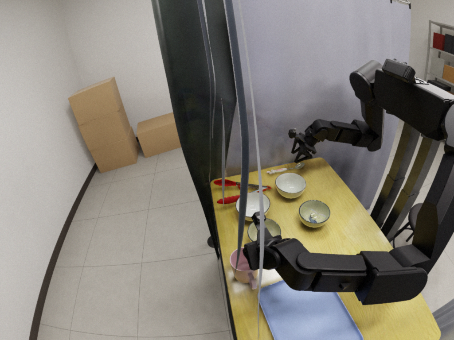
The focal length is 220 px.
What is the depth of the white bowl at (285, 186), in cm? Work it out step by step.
Physical size: about 12.5 cm
Edge pixels: (275, 185), (305, 185)
Apparent size = 305 - 275 = 30 px
Distance = focal length * physical size / apparent size = 220 * 12.5 / 30 = 91.7 cm
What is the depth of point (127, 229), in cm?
179.8
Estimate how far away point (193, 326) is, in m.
1.083
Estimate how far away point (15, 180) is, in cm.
121.2
